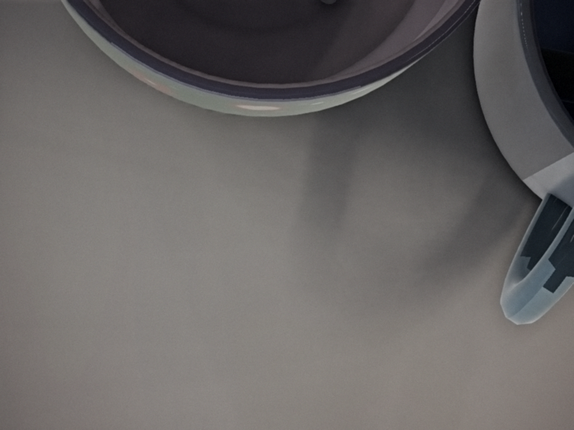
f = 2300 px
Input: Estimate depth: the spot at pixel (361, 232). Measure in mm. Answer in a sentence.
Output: The image puts the spot at pixel (361, 232) at a depth of 653 mm.
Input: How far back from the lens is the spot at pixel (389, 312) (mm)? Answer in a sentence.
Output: In camera coordinates, the spot at pixel (389, 312) has a depth of 651 mm.
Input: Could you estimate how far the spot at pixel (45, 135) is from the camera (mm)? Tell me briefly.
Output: The spot at pixel (45, 135) sits 648 mm from the camera.
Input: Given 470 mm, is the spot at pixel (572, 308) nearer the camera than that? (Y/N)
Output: N
